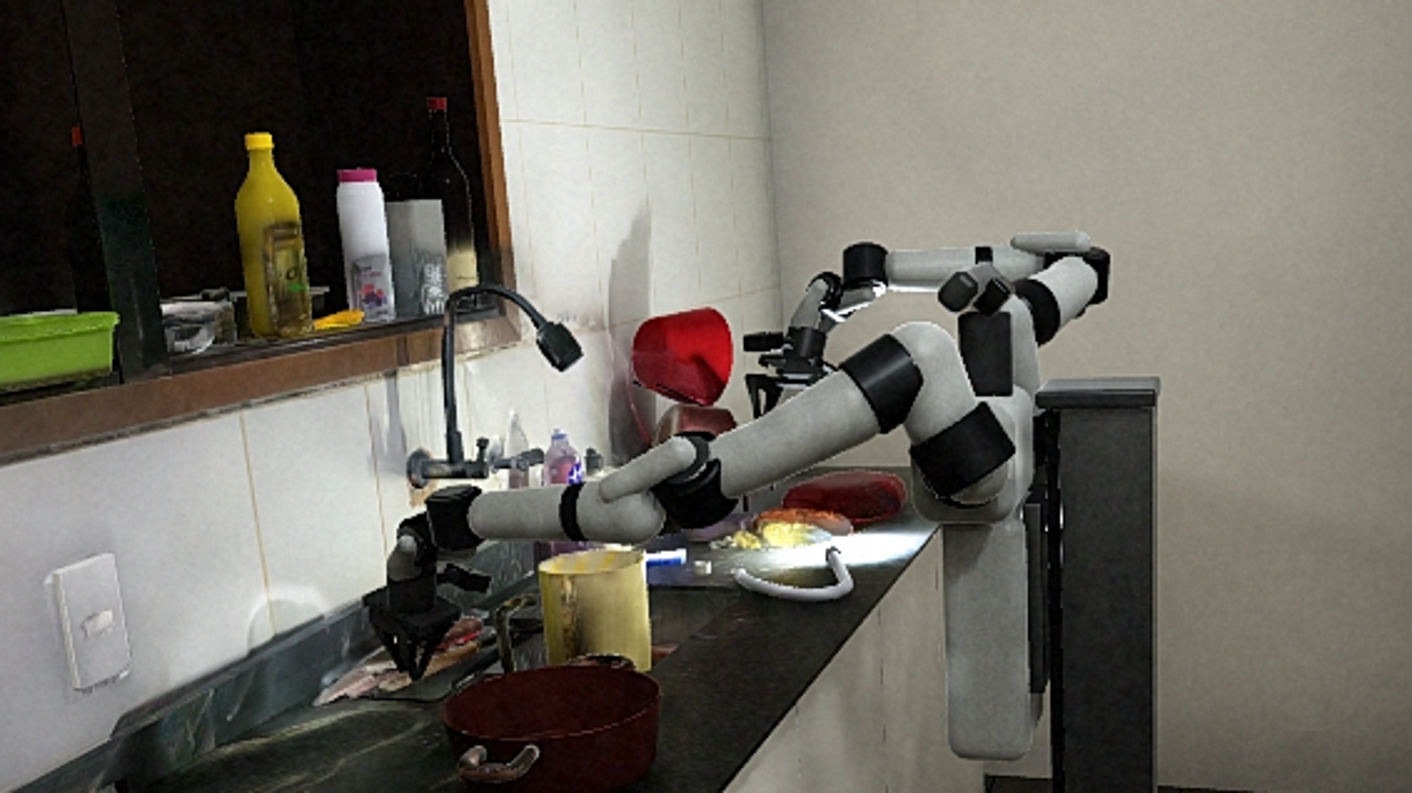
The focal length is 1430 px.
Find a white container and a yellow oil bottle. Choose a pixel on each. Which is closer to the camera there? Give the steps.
White container: at (372, 302), depth: about 196.9 cm
Yellow oil bottle: at (268, 213), depth: about 171.7 cm
Compare the depths: 171.7 < 196.9
Closer: yellow oil bottle
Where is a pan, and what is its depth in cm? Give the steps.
Position in the image: (525, 741)
Edge pixels: (454, 758), (661, 711)
Size in pixels = sqrt((661 - 454)^2 + (758 - 711)^2) = 212 px
Real size: about 20.2 cm
Distance from the camera = focal length * real size / size in pixels = 1430 * 20.2 / 212 = 136.3 cm
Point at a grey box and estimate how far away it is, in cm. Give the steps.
Position in the image: (425, 245)
Edge pixels: (410, 174), (422, 316)
Size in pixels = sqrt((422 - 410)^2 + (316 - 174)^2) = 143 px
Real size: about 20.5 cm
Distance from the camera = focal length * real size / size in pixels = 1430 * 20.5 / 143 = 205.0 cm
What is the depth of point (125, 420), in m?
1.448
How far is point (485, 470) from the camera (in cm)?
195.5
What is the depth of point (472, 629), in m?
1.892
